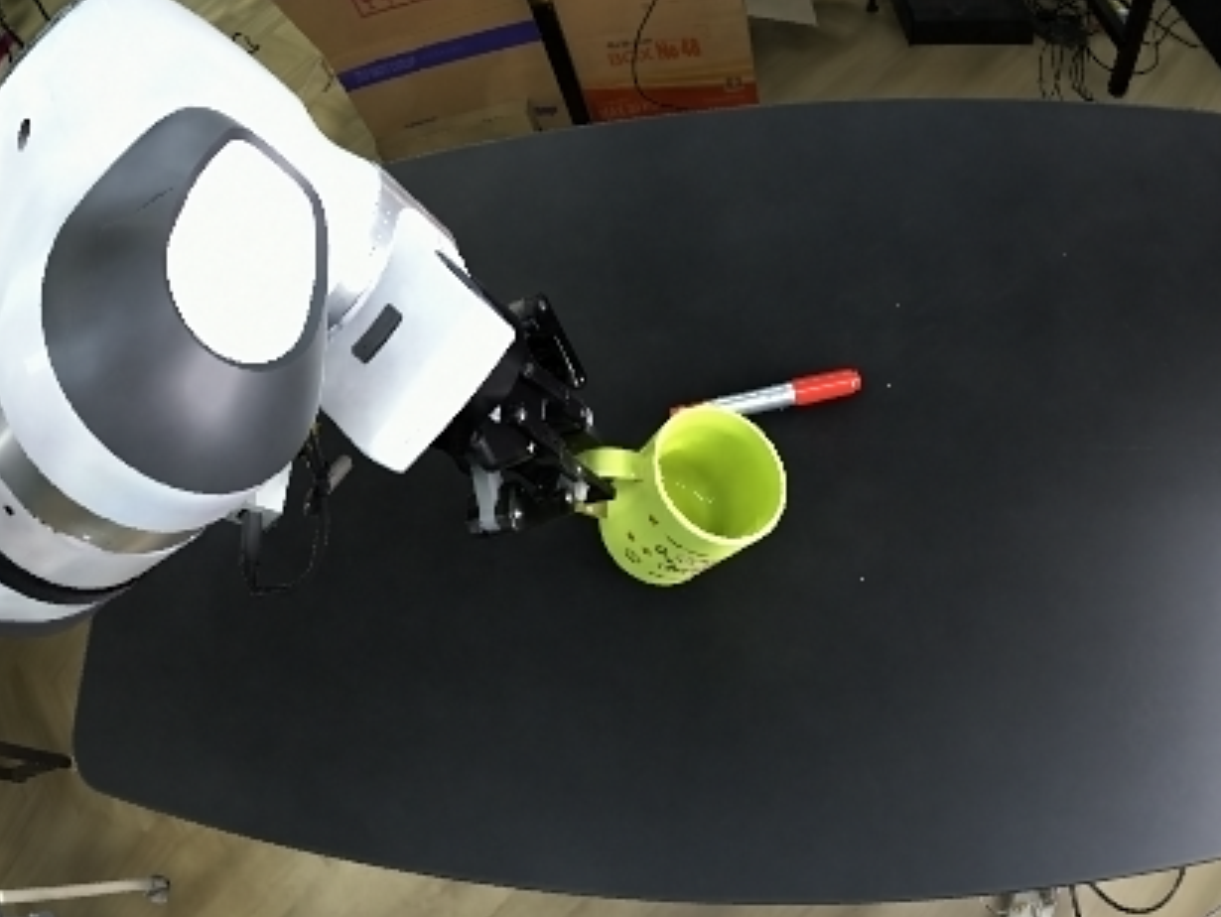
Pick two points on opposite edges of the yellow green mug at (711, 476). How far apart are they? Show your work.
True size: about 12.1 cm
Opposite edges: (601, 532), (772, 446)
Size in the image = sqrt((772 - 601)^2 + (532 - 446)^2) = 191 px
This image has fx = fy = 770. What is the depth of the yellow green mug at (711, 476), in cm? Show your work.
Distance = focal length * true size / size in the image = 770 * 12.1 / 191 = 48.8 cm
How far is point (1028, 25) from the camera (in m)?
1.64
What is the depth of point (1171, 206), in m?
0.59
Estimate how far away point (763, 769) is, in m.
0.46
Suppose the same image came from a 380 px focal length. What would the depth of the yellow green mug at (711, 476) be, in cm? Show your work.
Distance = focal length * true size / size in the image = 380 * 12.1 / 191 = 24.1 cm
